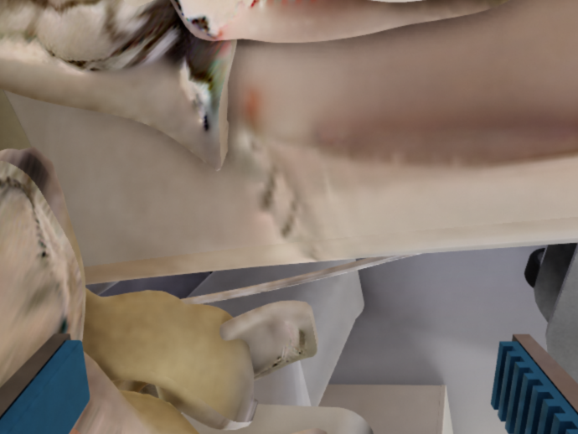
(1) For this image, determine the depth of the spot at pixel (355, 2). (in millimetres)
Solution: 157mm
(2) For this image, determine the depth of the spot at pixel (220, 139). (in millimetres)
Solution: 189mm
(3) For this image, determine the depth of the spot at pixel (249, 253). (in millimetres)
Solution: 223mm
(4) For this image, determine the depth of the thin off-white strip at (250, 291). (in millimetres)
Solution: 283mm
(5) For this image, determine the depth of the spot at pixel (490, 114). (in millimetres)
Solution: 173mm
(6) For this image, determine the depth of the spot at pixel (406, 118). (in millimetres)
Solution: 182mm
